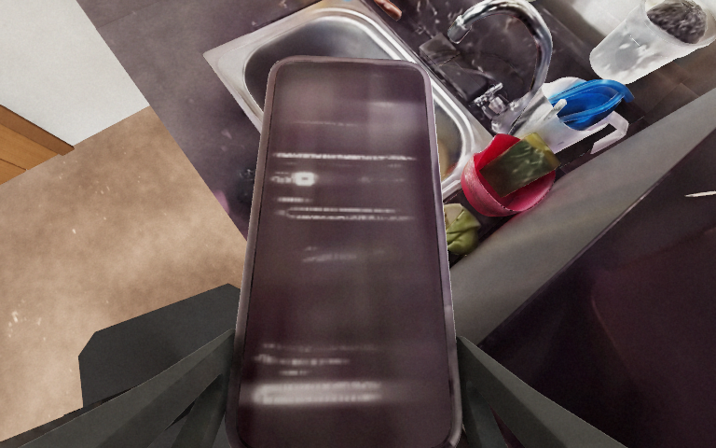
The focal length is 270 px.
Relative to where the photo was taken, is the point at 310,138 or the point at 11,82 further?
the point at 11,82

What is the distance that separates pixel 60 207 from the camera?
4.396 feet

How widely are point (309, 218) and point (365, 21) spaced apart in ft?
2.194

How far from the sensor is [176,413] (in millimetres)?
66

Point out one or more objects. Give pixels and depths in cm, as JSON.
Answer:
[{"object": "chrome tap", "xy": [539, 35], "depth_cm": 34.6}, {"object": "green cloth", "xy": [456, 233], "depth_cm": 43.8}, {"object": "green sponge", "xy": [523, 156], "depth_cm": 42.8}, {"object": "white plastic container", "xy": [536, 111], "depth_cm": 40.7}]

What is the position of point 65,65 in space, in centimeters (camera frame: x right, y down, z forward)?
(-128.5, -69.5, 117.4)

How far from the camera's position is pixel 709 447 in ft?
0.450

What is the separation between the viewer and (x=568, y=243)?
0.189 meters

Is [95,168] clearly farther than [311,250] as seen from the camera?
Yes

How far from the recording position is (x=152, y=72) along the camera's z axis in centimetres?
53.3

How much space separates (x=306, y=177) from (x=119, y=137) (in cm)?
191.8

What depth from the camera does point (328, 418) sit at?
9.0cm

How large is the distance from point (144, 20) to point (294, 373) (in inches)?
31.77

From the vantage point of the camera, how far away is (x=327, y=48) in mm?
665

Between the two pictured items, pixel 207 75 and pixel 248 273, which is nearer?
pixel 248 273

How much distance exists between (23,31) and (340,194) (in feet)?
5.656

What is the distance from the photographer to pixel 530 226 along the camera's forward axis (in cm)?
32.0

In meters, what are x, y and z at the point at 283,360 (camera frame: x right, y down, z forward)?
(-0.026, 0.048, 0.094)
